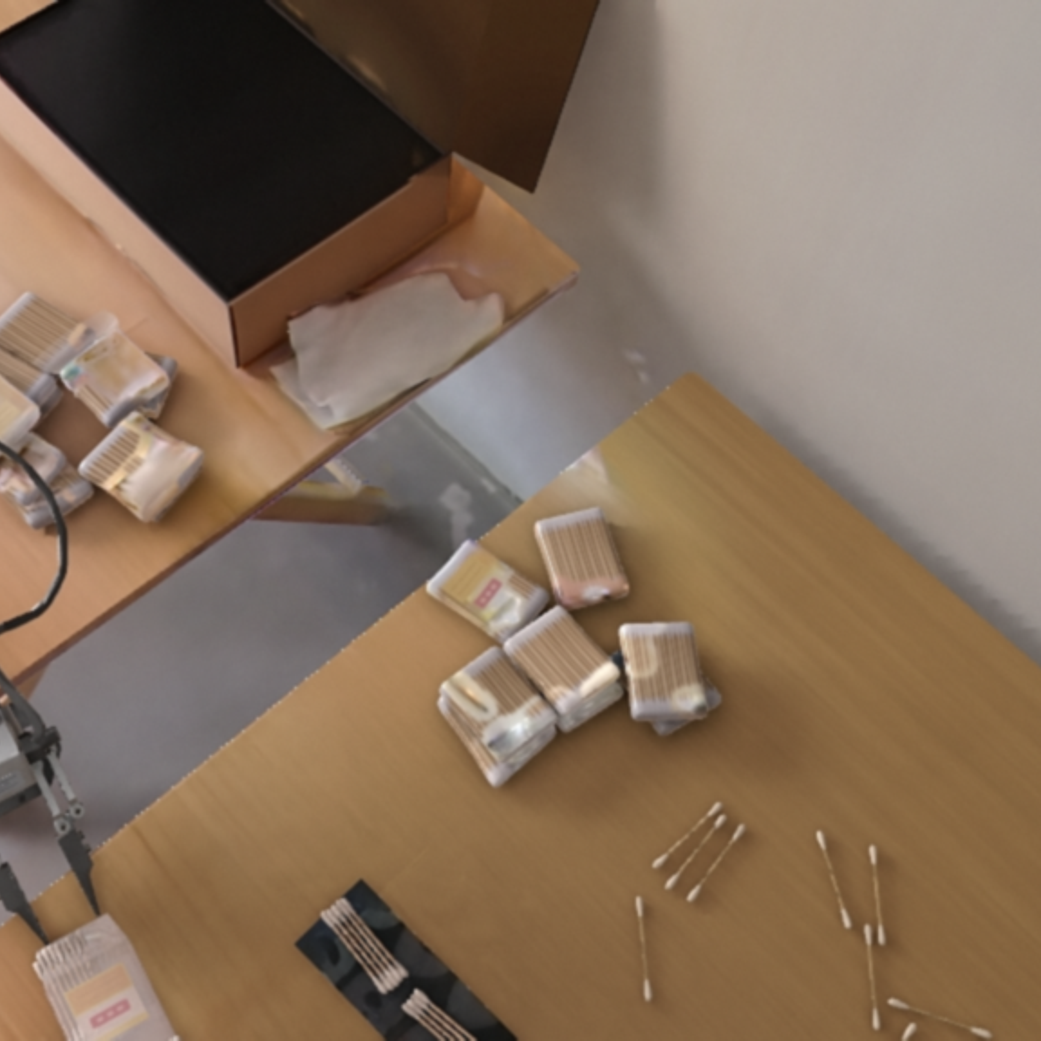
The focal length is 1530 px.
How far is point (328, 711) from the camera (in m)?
1.098
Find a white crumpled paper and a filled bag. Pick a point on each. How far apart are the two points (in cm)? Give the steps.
White crumpled paper: at (333, 376), depth: about 122.6 cm
Filled bag: at (134, 445), depth: about 116.4 cm
Offset in the image plane: about 15.8 cm
Depth offset = 122.6 - 116.4 = 6.2 cm
Straight-line distance = sqrt(offset in the image plane^2 + depth offset^2) = sqrt(15.8^2 + 6.2^2) = 17.0 cm
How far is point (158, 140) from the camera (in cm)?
124.7
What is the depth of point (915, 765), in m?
1.100
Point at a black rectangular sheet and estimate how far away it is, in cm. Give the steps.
Location: (375, 917)
Edge pixels: (372, 1024), (438, 959)
Apparent size = sqrt((438 - 372)^2 + (1024 - 959)^2) = 93 px
True size: about 6.0 cm
Depth = focal length * true size / apparent size = 1530 * 6.0 / 93 = 98.7 cm
